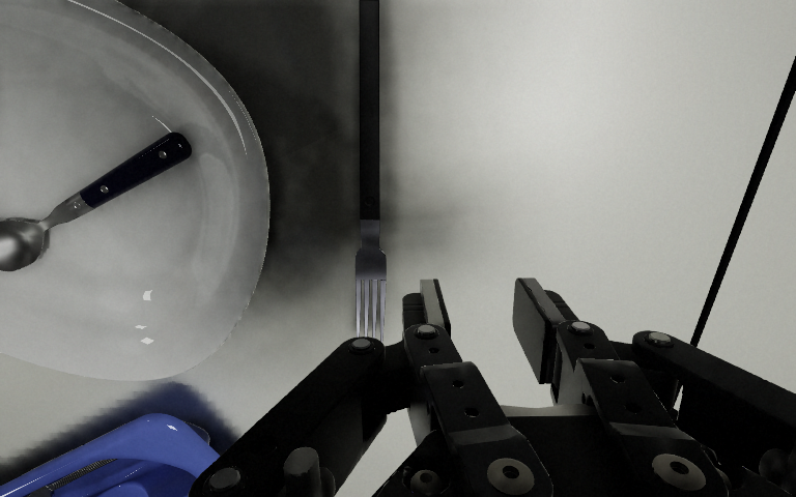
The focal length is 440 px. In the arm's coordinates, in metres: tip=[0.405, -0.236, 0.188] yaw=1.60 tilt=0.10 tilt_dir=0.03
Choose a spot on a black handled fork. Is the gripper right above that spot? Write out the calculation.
Black handled fork: pixel (368, 10)
Spot straight below the gripper: (446, 208)
Offset right in the picture ≈ -0.041 m
Offset up in the picture ≈ 0.104 m
Picture right, in the arm's axes = (cos(yaw), sin(yaw)) = (cos(1.60), sin(1.60)) = (-0.029, 1.000)
Picture up, in the arm's axes = (-sin(yaw), cos(yaw)) = (-1.000, -0.029)
Move = offset right · picture right + offset up · picture up = -0.041 · (-0.029, 1.000) + 0.104 · (-1.000, -0.029) = (-0.103, -0.044) m
Target = tip + move = (0.405, -0.236) + (-0.103, -0.044) = (0.302, -0.280) m
Distance to move = √((-0.103)² + (-0.044)²) = 0.112 m
Lined up (within 0.02 m)? 0.112 ≥ 0.02, so no
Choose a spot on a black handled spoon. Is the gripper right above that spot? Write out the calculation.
Black handled spoon: pixel (148, 164)
Spot straight below the gripper: (446, 208)
Offset right in the picture ≈ -0.162 m
Offset up in the picture ≈ 0.033 m
Picture right, in the arm's axes = (cos(yaw), sin(yaw)) = (cos(1.60), sin(1.60)) = (-0.029, 1.000)
Picture up, in the arm's axes = (-sin(yaw), cos(yaw)) = (-1.000, -0.029)
Move = offset right · picture right + offset up · picture up = -0.162 · (-0.029, 1.000) + 0.033 · (-1.000, -0.029) = (-0.028, -0.163) m
Target = tip + move = (0.405, -0.236) + (-0.028, -0.163) = (0.377, -0.399) m
Distance to move = √((-0.028)² + (-0.163)²) = 0.165 m
Lined up (within 0.02 m)? 0.165 ≥ 0.02, so no
